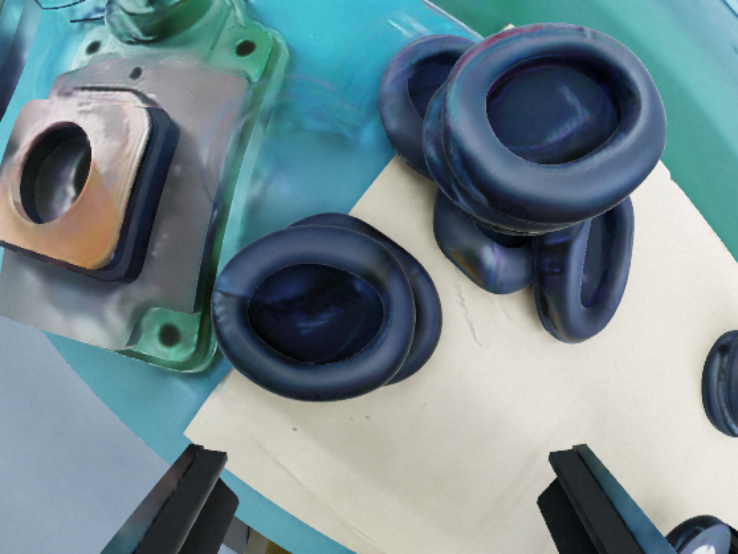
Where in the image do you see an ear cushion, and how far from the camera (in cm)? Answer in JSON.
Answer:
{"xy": [709, 382], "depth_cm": 21.0}

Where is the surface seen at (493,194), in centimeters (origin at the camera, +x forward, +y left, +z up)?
(11.5, -3.8, 2.5)

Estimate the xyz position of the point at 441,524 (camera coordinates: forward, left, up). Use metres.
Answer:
(0.202, -0.042, -0.147)

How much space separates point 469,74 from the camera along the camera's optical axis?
120 millimetres

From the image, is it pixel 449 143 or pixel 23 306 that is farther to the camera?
pixel 23 306

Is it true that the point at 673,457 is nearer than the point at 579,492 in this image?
No

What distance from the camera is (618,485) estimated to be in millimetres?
74

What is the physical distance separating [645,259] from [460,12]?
21.7cm

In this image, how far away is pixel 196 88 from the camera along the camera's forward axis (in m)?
0.179

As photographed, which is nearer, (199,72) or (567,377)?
(199,72)

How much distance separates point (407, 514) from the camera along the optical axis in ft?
0.661

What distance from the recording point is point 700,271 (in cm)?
22.8

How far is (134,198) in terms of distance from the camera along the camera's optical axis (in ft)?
0.513

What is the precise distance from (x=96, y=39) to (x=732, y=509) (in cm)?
65.5

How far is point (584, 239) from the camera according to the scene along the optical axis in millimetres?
171

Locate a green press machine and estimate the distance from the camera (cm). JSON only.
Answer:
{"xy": [178, 161], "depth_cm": 17.6}

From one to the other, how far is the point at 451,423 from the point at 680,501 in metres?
0.228

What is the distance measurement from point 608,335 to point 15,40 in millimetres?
321

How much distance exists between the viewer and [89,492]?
0.851m
